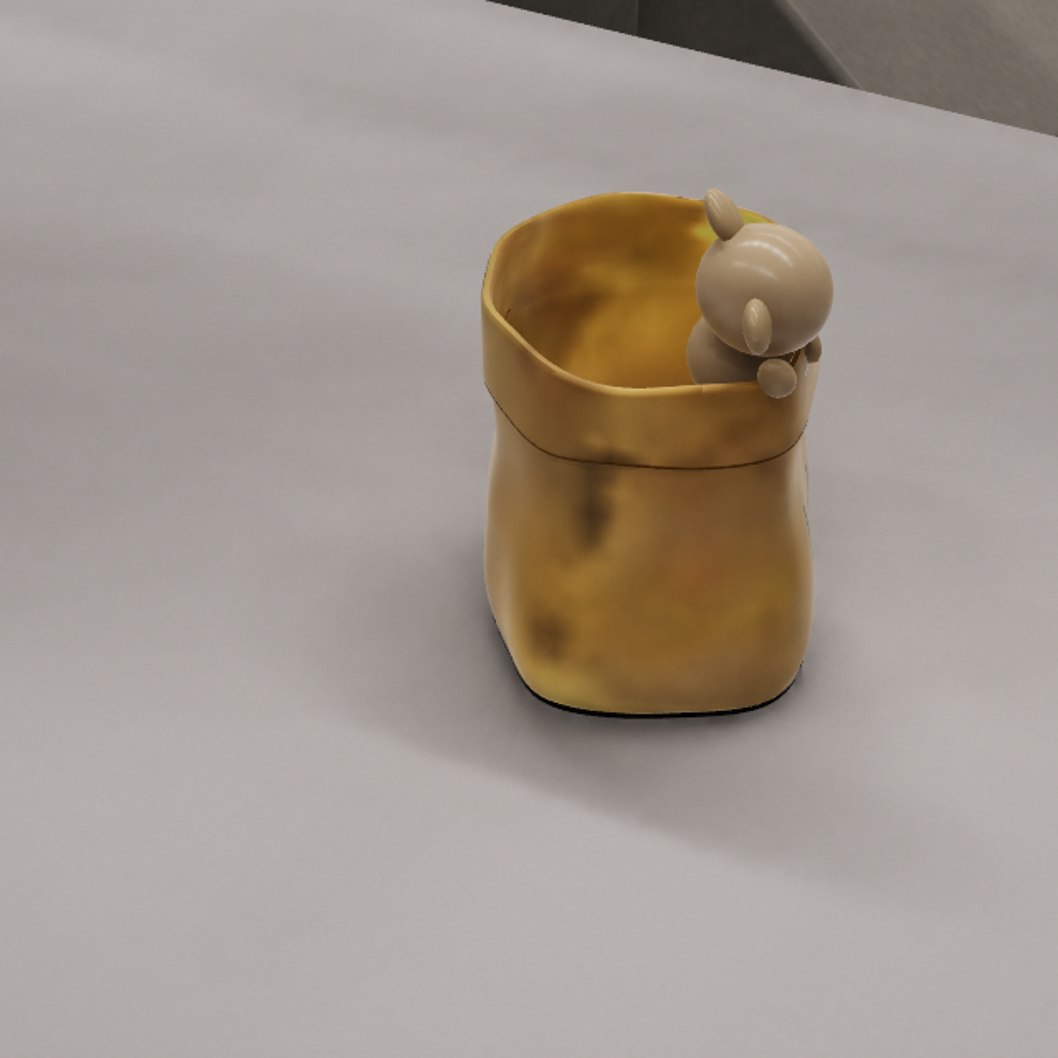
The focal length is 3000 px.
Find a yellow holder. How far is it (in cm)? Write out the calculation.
Location: (637, 582)
Endpoints: (657, 193), (657, 719)
Size in pixels = 719 - 193 = 526 px
Physical size ≈ 11.1 cm
Depth = focal length · physical size / size in pixels = 3000 · 11.1 / 526 = 63.3 cm
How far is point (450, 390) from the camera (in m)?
0.703
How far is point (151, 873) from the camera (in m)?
0.554
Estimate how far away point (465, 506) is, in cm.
66.1
